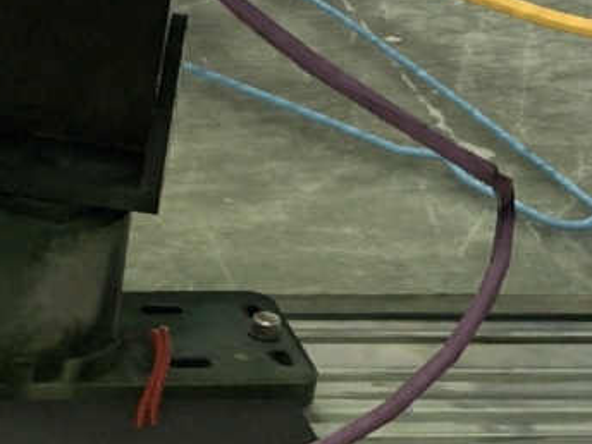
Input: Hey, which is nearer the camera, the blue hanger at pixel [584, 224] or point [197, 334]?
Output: point [197, 334]
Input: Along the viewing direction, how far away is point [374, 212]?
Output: 1251 mm
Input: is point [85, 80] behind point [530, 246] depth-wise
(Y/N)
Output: N
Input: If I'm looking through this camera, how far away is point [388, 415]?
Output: 1001 mm
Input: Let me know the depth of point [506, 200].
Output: 1036 mm
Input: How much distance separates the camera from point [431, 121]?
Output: 1348 mm
